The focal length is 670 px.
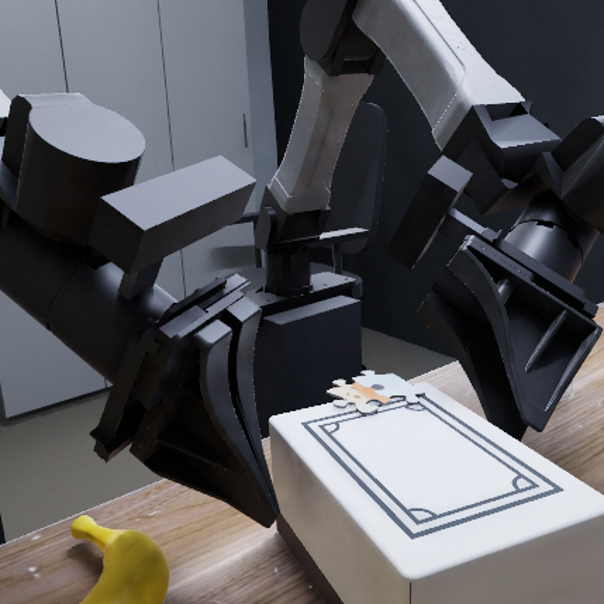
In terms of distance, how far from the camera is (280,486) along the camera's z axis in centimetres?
41.2

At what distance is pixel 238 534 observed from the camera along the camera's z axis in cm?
43.8

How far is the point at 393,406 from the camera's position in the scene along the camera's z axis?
0.42 meters

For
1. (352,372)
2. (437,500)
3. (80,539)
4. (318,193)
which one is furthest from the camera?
(352,372)

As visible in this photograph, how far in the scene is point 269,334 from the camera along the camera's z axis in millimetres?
868

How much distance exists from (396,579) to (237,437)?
10.5 cm

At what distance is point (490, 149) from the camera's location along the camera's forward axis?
52.1 cm

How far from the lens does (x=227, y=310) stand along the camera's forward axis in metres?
0.33

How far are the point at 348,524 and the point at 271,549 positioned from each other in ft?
0.39

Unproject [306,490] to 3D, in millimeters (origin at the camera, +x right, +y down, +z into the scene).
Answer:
(2, 104, 371)

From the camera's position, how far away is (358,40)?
2.205ft

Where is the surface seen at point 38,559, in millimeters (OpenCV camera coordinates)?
(-166, 162, 419)

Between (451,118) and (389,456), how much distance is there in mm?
306

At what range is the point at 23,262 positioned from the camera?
350 millimetres

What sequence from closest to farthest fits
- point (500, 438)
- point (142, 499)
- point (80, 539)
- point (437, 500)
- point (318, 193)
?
1. point (437, 500)
2. point (500, 438)
3. point (80, 539)
4. point (142, 499)
5. point (318, 193)

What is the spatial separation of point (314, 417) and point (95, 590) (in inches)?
6.09

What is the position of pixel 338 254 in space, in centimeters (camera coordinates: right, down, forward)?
(12.3, -16.3, 226.3)

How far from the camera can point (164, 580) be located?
0.36 metres

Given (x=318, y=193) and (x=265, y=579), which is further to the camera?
(x=318, y=193)

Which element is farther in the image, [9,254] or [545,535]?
[9,254]

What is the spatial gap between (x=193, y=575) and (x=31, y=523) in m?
1.74

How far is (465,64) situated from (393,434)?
0.33m

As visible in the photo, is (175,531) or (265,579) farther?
(175,531)
